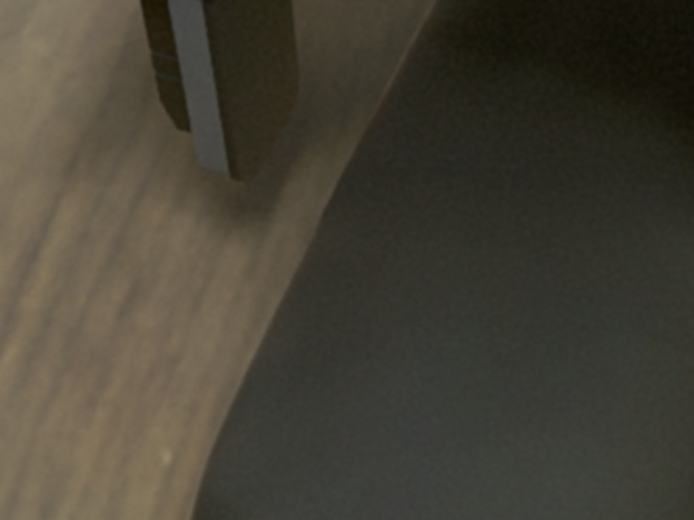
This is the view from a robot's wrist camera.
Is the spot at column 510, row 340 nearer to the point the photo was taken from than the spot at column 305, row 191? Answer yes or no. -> yes
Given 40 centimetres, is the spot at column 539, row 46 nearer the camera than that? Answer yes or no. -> yes
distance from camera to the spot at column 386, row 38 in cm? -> 27.3 centimetres
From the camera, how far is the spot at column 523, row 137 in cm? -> 20.7 centimetres
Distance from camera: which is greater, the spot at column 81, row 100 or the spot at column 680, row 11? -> the spot at column 81, row 100
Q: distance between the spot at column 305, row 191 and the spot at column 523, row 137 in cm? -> 5.5 centimetres
